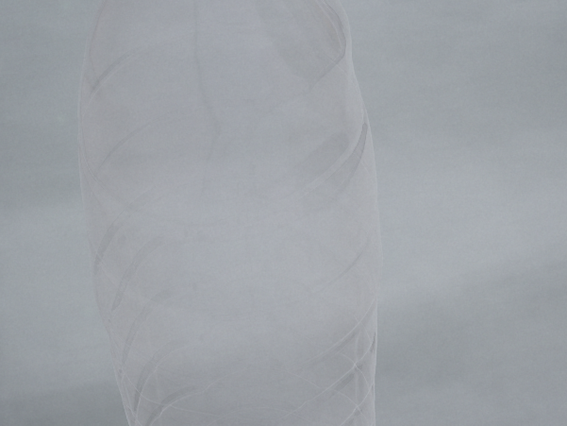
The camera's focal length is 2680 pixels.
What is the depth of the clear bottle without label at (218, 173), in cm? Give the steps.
Actual span: about 6.0 cm
Endpoints: (80, 186), (374, 160)
Span in the image = sqrt((374 - 80)^2 + (186 - 160)^2) = 295 px
Depth = focal length * actual span / span in the image = 2680 * 6.0 / 295 = 54.5 cm
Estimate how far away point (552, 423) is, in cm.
67.2
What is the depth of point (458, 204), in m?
0.72
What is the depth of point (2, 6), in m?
0.78
